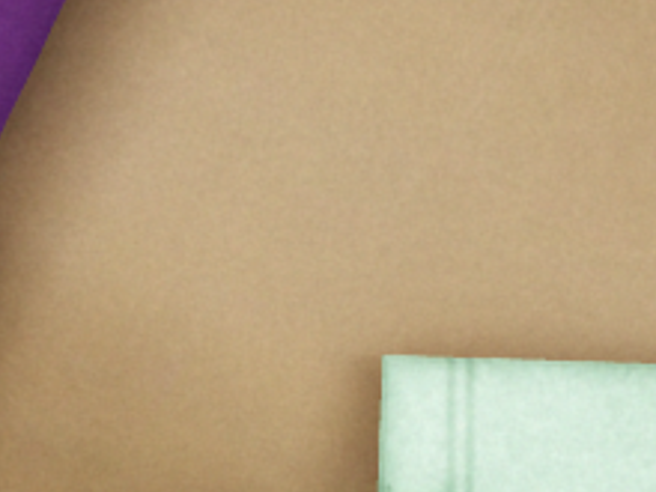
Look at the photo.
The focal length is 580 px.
Point (46, 216) is at a depth of 159 mm.
Point (156, 454) is at a depth of 142 mm.
Point (162, 186) is at a depth of 156 mm.
Point (398, 412) is at a depth of 117 mm.
Point (499, 308) is at a depth of 137 mm.
Point (210, 418) is at a depth of 142 mm.
